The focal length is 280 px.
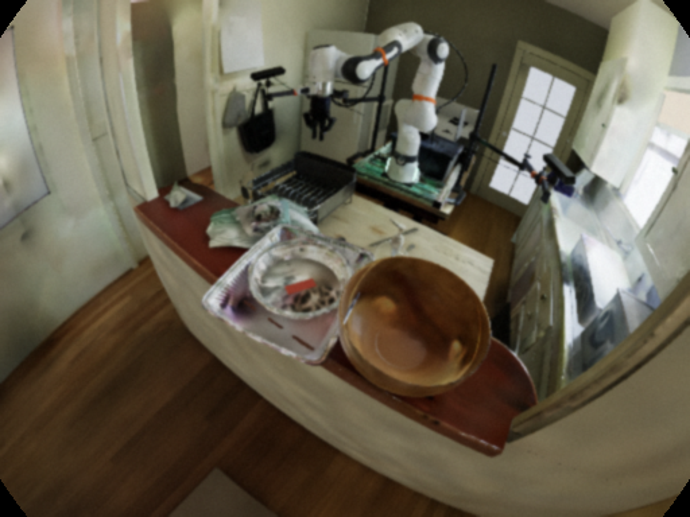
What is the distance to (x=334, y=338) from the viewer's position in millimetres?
477

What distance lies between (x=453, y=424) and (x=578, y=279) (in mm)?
1064

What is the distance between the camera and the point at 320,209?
95.1 cm

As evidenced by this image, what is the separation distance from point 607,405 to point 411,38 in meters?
1.182

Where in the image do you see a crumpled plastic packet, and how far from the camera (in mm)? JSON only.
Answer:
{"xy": [263, 218], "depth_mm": 707}

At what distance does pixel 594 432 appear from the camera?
283mm

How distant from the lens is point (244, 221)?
2.405ft

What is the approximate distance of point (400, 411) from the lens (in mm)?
463

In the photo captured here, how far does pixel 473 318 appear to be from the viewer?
1.664ft

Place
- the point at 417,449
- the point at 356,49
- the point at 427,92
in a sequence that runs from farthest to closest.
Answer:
the point at 356,49
the point at 427,92
the point at 417,449

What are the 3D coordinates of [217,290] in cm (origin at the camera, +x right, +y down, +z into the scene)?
(-24.9, 6.2, 51.3)

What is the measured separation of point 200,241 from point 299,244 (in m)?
0.289

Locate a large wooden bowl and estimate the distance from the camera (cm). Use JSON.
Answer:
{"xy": [441, 322], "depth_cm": 56.0}

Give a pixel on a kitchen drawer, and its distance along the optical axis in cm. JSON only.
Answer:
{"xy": [526, 333], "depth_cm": 118.7}

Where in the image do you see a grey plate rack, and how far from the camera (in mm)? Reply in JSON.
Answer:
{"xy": [297, 185], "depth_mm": 1195}

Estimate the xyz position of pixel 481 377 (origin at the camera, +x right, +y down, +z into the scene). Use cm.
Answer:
(28.3, 24.7, 50.1)

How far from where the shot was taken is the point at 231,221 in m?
0.759

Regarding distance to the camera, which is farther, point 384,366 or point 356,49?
point 356,49

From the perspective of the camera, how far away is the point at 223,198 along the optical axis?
858 millimetres

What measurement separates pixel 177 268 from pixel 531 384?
3.895ft

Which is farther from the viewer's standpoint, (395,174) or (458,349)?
(395,174)

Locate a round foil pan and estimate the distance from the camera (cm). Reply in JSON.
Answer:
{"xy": [299, 273], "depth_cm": 63.5}
